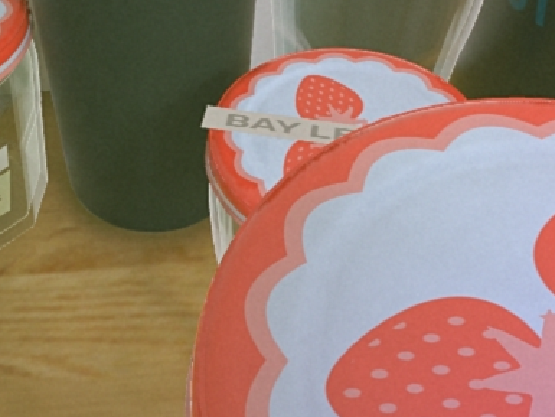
Operator: What is the distance between the camera and the surface at x=289, y=196 in mm?
Robot: 99 mm
Operator: Tell which is farther away: the surface at x=339, y=388 or the surface at x=65, y=123.
Robot: the surface at x=65, y=123
Operator: Compute the depth of the surface at x=221, y=80 in camera coordinates. Give it in mm.
Robot: 297 mm
